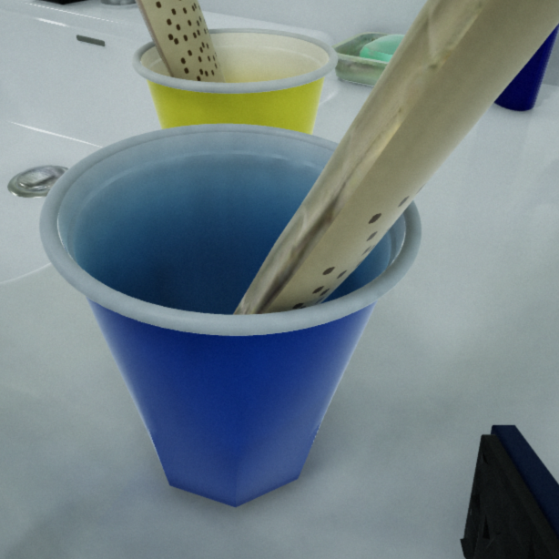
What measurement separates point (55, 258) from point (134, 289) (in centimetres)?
4.9

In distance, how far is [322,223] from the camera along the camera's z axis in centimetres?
7.3

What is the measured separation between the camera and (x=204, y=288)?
15.8 centimetres

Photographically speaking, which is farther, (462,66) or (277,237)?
(277,237)

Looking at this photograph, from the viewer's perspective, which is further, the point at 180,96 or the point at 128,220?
the point at 180,96

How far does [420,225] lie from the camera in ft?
0.349

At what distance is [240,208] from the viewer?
0.485ft

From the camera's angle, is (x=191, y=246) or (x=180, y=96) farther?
(x=180, y=96)

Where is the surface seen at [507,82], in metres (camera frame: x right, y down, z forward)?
(0.027, -0.023, 0.064)

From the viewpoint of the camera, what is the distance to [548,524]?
2.73 inches

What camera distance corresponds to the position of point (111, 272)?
129 mm

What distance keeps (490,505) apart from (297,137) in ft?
0.305

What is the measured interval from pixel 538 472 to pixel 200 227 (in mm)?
101

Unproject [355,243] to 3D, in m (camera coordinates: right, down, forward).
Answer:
(0.011, -0.005, 0.077)

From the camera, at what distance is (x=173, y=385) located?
102mm

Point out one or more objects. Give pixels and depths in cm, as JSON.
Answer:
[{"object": "toothbrush sachet", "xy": [337, 229], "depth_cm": 7.2}, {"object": "chrome sink drain stopper", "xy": [28, 183], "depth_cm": 53.5}]

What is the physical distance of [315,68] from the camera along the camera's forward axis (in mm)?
212

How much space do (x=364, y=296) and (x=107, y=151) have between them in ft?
0.234
